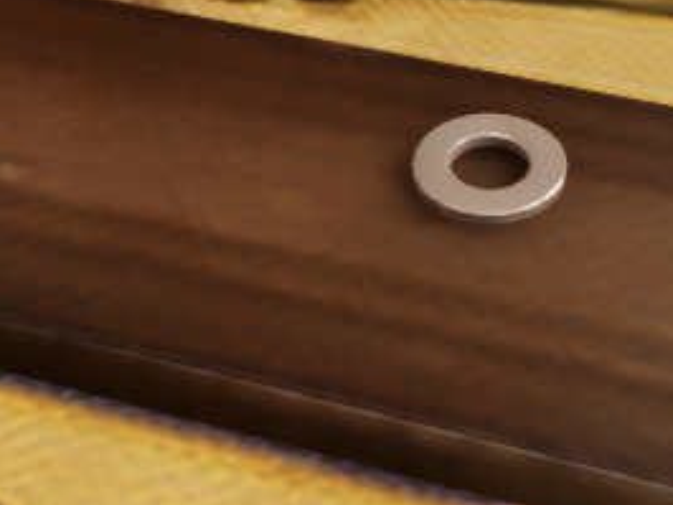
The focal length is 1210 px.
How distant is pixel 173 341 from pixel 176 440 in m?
0.013

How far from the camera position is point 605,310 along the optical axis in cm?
16.1

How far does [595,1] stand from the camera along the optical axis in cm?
22.8

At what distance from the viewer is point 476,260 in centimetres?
17.0

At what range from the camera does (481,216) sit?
17.2 centimetres

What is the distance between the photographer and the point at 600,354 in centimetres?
15.6

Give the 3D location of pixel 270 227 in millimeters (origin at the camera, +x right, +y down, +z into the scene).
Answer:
(-9, -4, 178)

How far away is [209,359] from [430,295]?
31mm

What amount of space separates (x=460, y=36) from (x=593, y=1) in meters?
0.028

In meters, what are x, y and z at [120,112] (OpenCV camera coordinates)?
(-0.034, -0.022, 0.199)

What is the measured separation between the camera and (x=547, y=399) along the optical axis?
0.151m

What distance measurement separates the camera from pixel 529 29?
0.222 meters

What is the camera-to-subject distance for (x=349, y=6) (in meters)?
0.232
